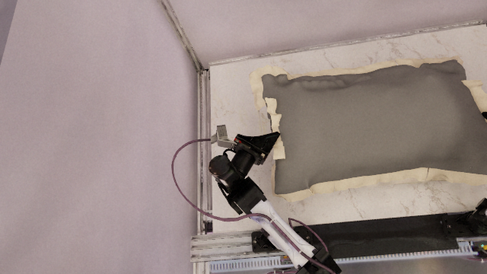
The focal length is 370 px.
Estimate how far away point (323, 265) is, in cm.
80.9
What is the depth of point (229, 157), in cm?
140.9
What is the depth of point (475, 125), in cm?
102.8
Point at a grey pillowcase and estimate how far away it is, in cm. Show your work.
Location: (378, 138)
Edge pixels: (280, 133), (482, 115)
Span in pixels = √((482 − 280)² + (133 − 115)²) = 203 px
True span ≈ 57.3 cm
Distance = focal length × true span / span in pixels = 370 × 57.3 / 203 = 104.4 cm
